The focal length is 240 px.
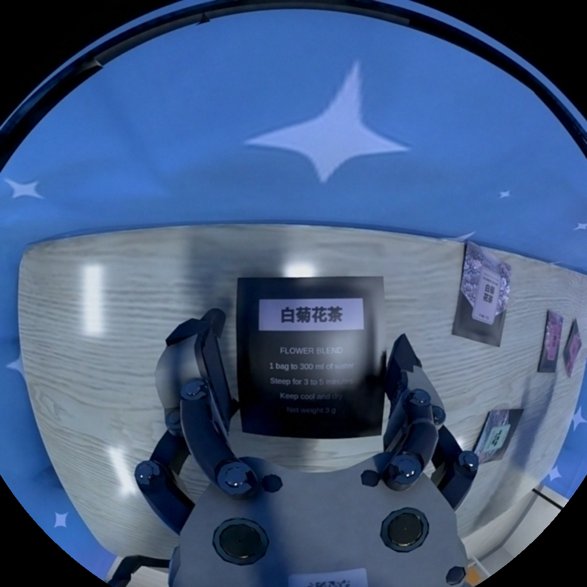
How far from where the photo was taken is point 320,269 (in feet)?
0.554

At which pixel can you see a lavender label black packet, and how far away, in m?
(321, 356), 0.115 m

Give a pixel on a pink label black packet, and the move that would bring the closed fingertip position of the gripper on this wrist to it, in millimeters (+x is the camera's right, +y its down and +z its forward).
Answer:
(545, 366), offset (352, 77, 60)

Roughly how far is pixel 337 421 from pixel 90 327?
0.208 m

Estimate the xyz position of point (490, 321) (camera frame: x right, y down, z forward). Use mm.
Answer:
(196, 28, 178)

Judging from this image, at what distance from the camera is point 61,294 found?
14.9cm

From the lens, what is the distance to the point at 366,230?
0.567 feet

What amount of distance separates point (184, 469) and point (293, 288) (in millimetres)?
189

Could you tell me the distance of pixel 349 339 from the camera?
0.116 meters

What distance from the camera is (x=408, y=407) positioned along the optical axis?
0.230ft

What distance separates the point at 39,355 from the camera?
0.470 feet

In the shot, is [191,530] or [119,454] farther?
[119,454]

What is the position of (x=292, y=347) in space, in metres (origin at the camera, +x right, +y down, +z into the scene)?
(-0.001, 0.027, 0.117)

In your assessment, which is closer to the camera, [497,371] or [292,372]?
[292,372]

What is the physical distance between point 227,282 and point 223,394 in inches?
3.27

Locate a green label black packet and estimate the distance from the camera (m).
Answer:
(505, 422), 0.182 m

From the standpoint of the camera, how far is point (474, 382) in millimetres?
180

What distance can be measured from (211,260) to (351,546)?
0.560 ft

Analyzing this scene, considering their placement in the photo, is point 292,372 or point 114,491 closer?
point 292,372

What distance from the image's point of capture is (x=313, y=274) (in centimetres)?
16.9
